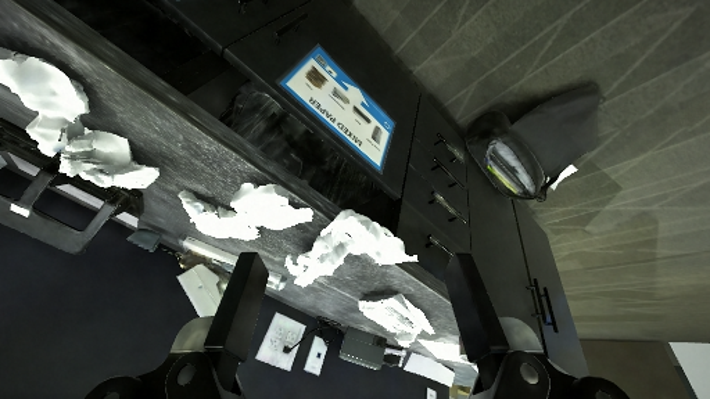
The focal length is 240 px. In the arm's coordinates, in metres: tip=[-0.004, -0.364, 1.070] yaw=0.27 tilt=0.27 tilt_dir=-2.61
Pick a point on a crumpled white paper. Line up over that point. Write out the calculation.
Crumpled white paper: at (21, 76)
Going straight down, the gripper lands: above the image
Offset right in the image ≈ -0.409 m
Offset up in the image ≈ -0.005 m
Image right, in the arm's axes = (cos(yaw), sin(yaw)) = (cos(0.27), sin(0.27)) = (0.964, 0.267)
Image up, in the arm's axes = (-sin(yaw), cos(yaw)) = (-0.267, 0.964)
Move = offset right × image right + offset up × image up = -0.409 × (0.964, 0.267) + (-0.005) × (-0.267, 0.964) = (-0.393, -0.114) m
Goal = tip + move = (-0.004, -0.364) + (-0.393, -0.114) = (-0.397, -0.478) m
Distance to move = √((-0.393)² + (-0.114)²) = 0.409 m
Lined up already (within 0.02 m)? 0.409 ≥ 0.02, so no
